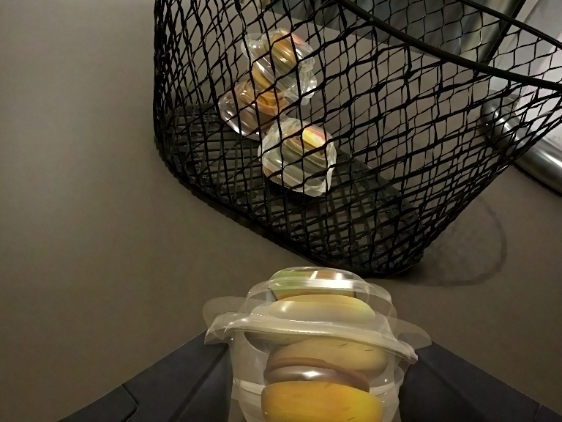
The surface at <17, 334> sits 15.7 centimeters from the camera.
Checking the surface at <118, 94> against the surface at <254, 217>, the farther from the camera turns out to be the surface at <118, 94>.
The surface at <516, 302> and the black mesh basket at <189, 174> sit about 17.0 centimeters from each other.
Looking at the surface at <94, 267> and the black mesh basket at <189, 174>, the camera sits closer to the surface at <94, 267>.
